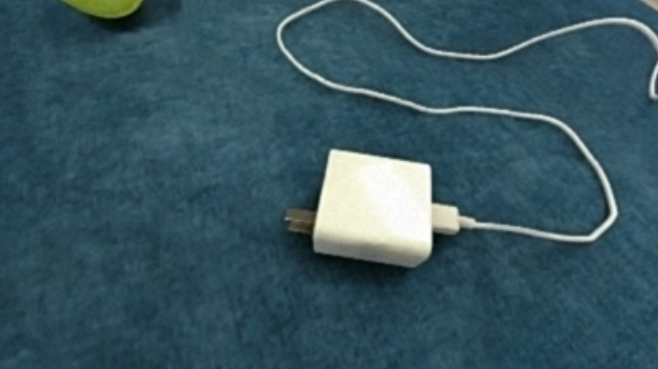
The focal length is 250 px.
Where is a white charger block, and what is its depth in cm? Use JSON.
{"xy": [374, 228], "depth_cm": 10.7}
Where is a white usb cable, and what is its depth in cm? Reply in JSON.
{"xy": [593, 235], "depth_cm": 13.2}
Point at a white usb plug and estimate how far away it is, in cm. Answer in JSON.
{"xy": [447, 217], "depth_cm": 12.3}
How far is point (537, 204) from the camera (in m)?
0.152
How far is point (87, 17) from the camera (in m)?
0.196
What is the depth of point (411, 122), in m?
0.174
